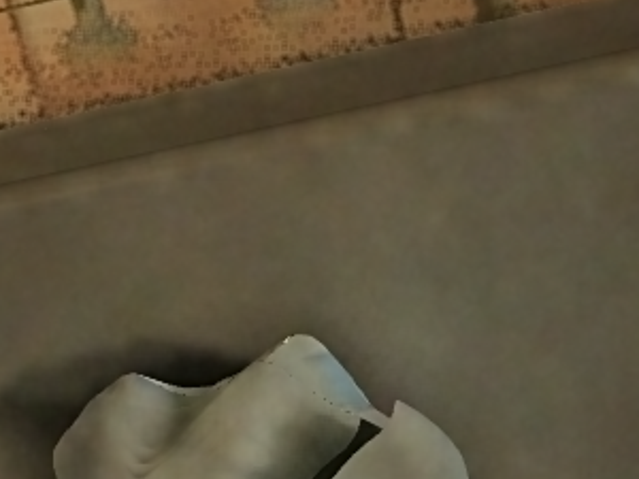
[request] depth from camera for the spot at pixel column 501, row 403
No need to be exact.
[reply] The spot at pixel column 501, row 403 sits about 5 inches away.
[request] What distance separates the spot at pixel column 401, row 113 from the camera? No need to be exact.
[reply] It's about 5 inches away.
[request] What's the 3D distance the spot at pixel column 269, row 416 to the spot at pixel column 237, row 188? No need to be exact.
[reply] Roughly 1 inch in a straight line.
[request] Work out how far the spot at pixel column 595, row 437 is from the spot at pixel column 401, row 113. No need to be exact.
[reply] Approximately 2 inches.
[request] The spot at pixel column 595, row 437 — depth? No need to be exact.
[reply] About 5 inches from the camera.
[request] From the camera, how far is the spot at pixel column 241, row 320? No need to be exact.
[reply] Around 5 inches.
